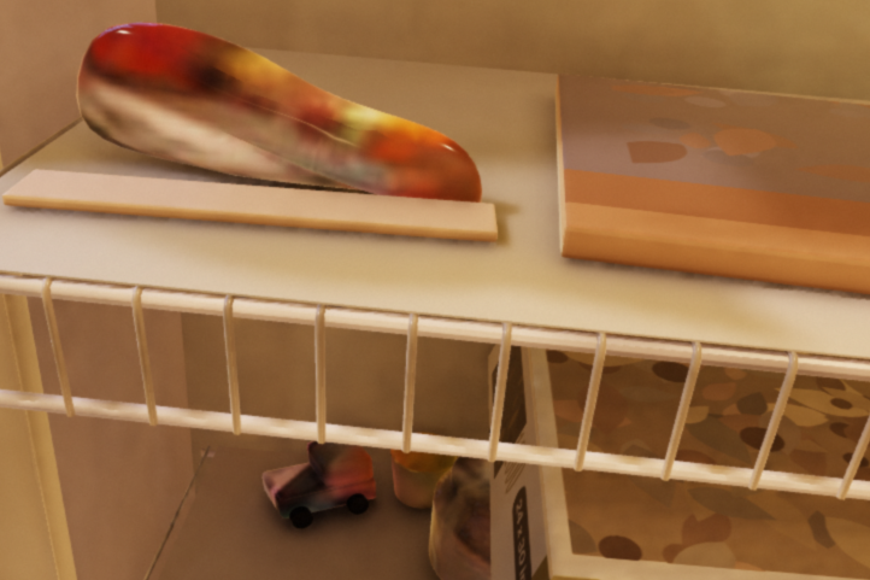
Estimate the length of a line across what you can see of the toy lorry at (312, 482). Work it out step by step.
True size ≈ 7.2 cm
Endpoints: (267, 494), (372, 468)
Apparent size = √((372 - 267)² + (494 - 468)²) = 108 px
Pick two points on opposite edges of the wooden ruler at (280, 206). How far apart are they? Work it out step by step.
True size ≈ 15.6 cm
Endpoints: (13, 186), (496, 223)
Apparent size = √((496 - 13)² + (223 - 186)²) = 484 px
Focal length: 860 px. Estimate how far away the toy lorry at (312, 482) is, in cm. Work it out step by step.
Depth = focal length × true size / apparent size = 860 × 7.2 / 108 = 57.3 cm
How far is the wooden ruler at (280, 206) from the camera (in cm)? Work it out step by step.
Depth = focal length × true size / apparent size = 860 × 15.6 / 484 = 27.7 cm
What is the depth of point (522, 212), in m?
0.30
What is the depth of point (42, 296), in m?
0.24
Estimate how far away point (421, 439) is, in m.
0.26
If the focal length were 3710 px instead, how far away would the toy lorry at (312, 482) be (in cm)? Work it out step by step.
Depth = focal length × true size / apparent size = 3710 × 7.2 / 108 = 247.3 cm
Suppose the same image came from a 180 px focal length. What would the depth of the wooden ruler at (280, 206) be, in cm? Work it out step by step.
Depth = focal length × true size / apparent size = 180 × 15.6 / 484 = 5.8 cm
